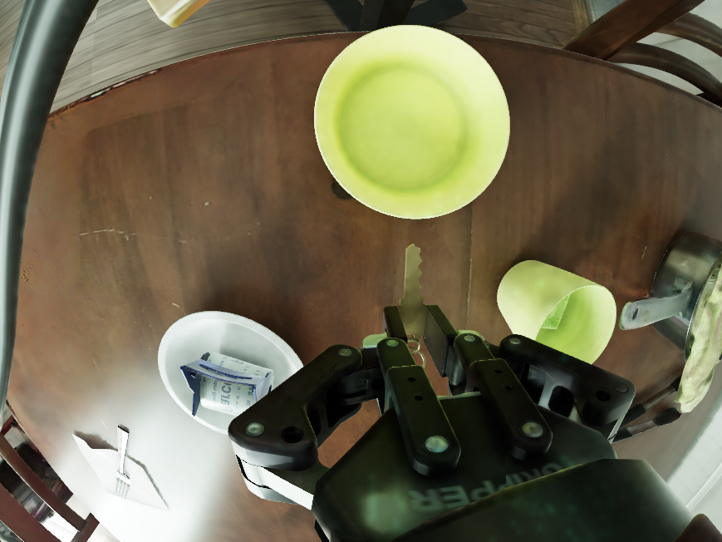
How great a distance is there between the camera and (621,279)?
10.62 inches

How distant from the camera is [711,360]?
185 mm

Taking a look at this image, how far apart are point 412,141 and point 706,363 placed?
0.367 meters

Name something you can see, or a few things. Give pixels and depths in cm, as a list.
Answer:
- steel pot [689,272]: 21.7 cm
- yellow-green bowl [419,130]: 21.7 cm
- key [415,310]: 16.6 cm
- kitchen utensils [647,404]: 32.7 cm
- light green cloth [709,315]: 18.7 cm
- tape dispenser [216,388]: 23.2 cm

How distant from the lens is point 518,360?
113 mm

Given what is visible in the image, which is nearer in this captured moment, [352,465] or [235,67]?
[352,465]

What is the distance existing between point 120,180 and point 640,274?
523mm

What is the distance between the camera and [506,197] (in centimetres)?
23.8

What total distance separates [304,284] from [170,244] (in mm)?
119

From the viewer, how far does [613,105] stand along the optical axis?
8.29 inches

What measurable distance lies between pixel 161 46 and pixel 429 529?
1255 mm

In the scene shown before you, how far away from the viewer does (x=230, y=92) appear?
204 mm

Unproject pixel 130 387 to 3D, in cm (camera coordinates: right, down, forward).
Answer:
(-26.2, 13.5, 29.2)

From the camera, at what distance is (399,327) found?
0.142 metres

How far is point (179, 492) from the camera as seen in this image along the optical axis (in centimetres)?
36.4

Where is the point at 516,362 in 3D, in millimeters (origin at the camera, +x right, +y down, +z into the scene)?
(61, 36, 116)

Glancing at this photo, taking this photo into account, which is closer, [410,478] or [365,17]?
[410,478]
